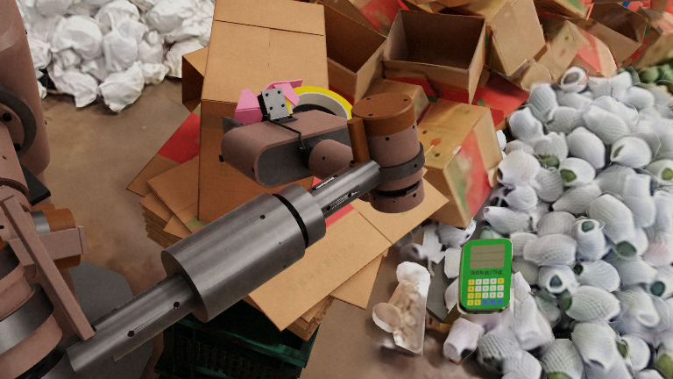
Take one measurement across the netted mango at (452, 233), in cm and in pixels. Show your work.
Physical span ≈ 13.6 cm
Endpoints: (435, 236), (473, 231)
Span in the image = √((473 − 435)² + (236 − 231)²) = 38 px
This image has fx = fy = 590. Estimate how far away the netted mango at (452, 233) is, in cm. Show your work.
Distance from the camera = focal length × physical span ÷ span in the image = 590 × 13.6 ÷ 38 = 211.2 cm
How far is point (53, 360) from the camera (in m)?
0.35
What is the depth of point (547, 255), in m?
1.94
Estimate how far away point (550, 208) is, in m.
2.13
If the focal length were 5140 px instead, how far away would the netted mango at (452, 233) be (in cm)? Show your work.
Distance from the camera = focal length × physical span ÷ span in the image = 5140 × 13.6 ÷ 38 = 1839.6 cm
